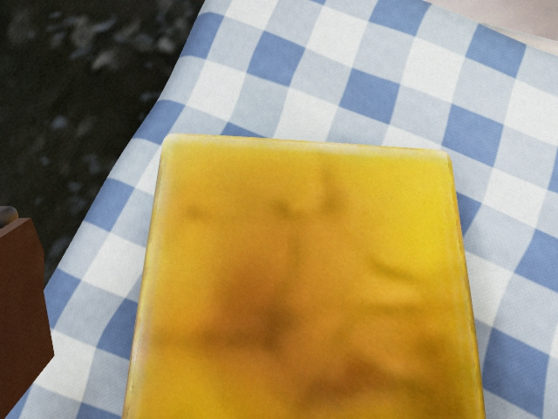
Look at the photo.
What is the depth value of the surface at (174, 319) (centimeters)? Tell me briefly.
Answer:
Estimated at 13.5 cm.
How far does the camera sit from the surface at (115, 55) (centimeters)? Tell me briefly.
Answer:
It's about 21.6 cm away.
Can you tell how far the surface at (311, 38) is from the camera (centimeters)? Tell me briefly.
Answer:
Approximately 19.5 cm.
